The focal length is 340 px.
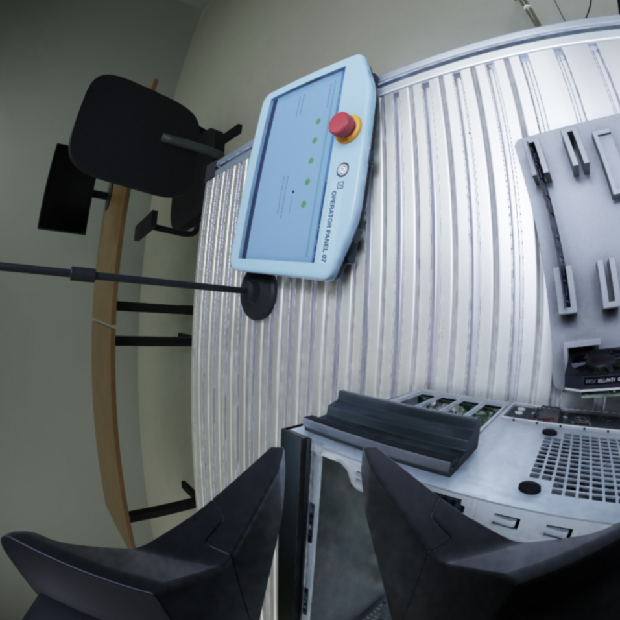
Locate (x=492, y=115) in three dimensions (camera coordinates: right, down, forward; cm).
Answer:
(17.8, -18.9, 25.7)

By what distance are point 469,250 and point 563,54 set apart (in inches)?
9.31

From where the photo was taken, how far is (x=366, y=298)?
1.226ft

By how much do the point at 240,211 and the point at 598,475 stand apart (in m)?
0.505

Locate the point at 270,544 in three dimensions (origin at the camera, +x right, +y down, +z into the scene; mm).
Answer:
(-10, 60, 71)

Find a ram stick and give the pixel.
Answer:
[567,293]

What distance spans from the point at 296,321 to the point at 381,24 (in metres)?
1.766

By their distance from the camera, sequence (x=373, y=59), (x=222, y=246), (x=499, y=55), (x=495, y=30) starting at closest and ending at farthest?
(x=499, y=55) < (x=222, y=246) < (x=495, y=30) < (x=373, y=59)

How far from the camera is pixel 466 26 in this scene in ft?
3.175

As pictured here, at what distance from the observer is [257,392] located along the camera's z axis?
1.616 ft

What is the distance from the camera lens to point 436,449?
14.4cm

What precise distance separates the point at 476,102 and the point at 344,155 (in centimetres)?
15.7

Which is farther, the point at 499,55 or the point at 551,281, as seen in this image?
the point at 499,55

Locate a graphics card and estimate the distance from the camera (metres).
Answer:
(609, 371), 0.141 metres

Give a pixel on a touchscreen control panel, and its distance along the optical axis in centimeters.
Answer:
(318, 139), 38.5 centimeters

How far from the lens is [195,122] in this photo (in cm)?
128.1

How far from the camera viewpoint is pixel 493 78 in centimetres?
26.1

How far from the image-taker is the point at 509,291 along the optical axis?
0.253m

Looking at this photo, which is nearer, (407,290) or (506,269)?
(506,269)

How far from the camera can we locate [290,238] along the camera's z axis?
0.407 m
